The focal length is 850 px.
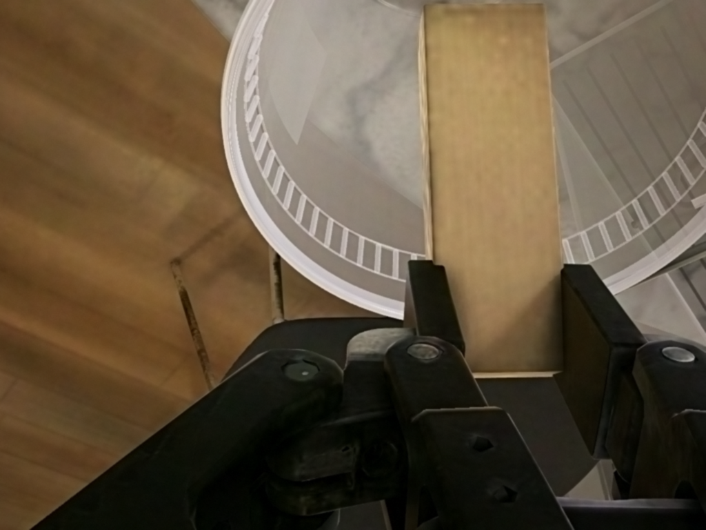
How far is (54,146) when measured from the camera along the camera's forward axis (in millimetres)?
1257

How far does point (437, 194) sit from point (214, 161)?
3.740 feet

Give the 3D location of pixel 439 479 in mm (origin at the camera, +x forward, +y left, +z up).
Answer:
(91, -9, -23)

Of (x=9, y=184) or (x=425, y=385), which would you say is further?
(x=9, y=184)

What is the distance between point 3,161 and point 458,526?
131.9cm

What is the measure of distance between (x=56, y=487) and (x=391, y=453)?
1937mm

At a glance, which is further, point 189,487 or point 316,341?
point 316,341

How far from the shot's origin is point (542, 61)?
0.17 m

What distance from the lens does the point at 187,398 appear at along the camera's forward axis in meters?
1.67

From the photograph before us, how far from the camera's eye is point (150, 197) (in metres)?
1.32

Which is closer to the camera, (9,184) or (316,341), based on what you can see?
(316,341)

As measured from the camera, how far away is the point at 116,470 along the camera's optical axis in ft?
0.32

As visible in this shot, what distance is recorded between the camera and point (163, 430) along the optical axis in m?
0.10

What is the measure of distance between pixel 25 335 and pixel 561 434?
101.0 centimetres

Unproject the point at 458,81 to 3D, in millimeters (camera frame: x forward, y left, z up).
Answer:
(171, -21, 37)

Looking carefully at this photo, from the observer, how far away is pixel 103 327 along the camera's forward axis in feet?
5.01

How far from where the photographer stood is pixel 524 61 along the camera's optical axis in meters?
0.17
